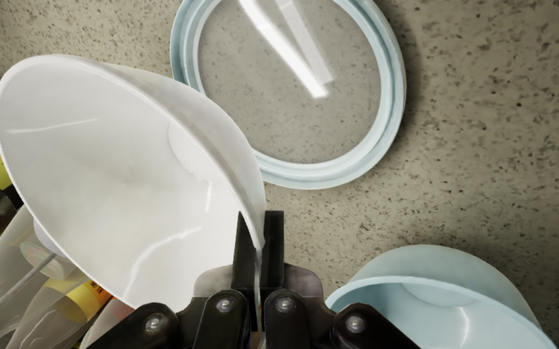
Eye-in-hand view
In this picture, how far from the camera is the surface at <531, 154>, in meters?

0.289 m

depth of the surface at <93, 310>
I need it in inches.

15.9 in

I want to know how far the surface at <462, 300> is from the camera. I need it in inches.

15.6 in

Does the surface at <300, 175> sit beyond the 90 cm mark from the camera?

no

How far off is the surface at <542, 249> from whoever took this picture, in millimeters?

332 mm

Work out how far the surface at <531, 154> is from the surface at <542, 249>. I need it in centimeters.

9.2 cm

